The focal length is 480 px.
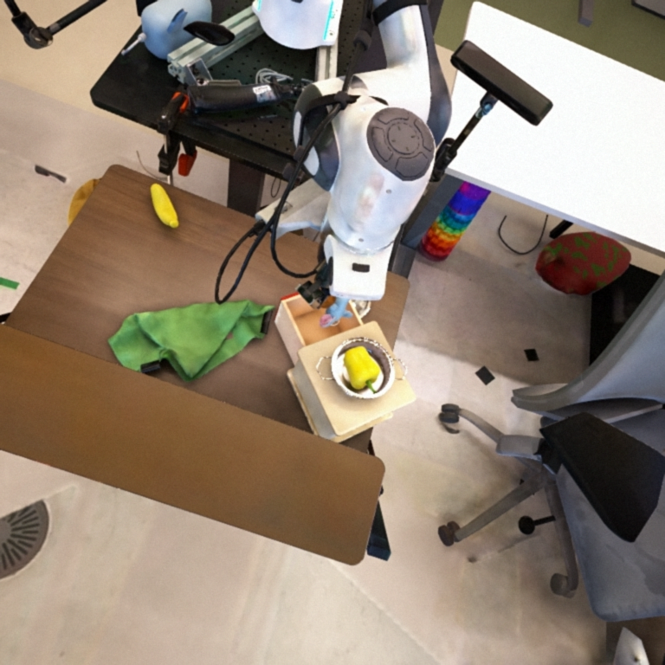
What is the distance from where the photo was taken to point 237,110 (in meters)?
0.96

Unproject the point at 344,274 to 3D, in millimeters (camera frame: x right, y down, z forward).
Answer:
(13, -66, 551)

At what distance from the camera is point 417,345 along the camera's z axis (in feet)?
5.68

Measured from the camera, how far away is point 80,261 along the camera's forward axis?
2.749ft

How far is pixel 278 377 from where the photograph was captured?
2.765 ft

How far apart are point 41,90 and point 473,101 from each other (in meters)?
1.57

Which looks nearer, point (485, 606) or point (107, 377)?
point (107, 377)

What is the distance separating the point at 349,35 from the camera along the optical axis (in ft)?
3.69

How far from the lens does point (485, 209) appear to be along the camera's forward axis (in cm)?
205.2

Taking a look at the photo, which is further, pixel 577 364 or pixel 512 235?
pixel 512 235

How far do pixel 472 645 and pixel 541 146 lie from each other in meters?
1.40

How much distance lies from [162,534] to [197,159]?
130.7 centimetres

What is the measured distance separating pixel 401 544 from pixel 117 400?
3.623ft

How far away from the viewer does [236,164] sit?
106.5 centimetres

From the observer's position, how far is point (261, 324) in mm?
871

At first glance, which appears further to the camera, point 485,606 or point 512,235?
point 512,235

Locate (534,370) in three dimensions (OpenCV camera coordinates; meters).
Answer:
(0.760, 0.142, 1.804)
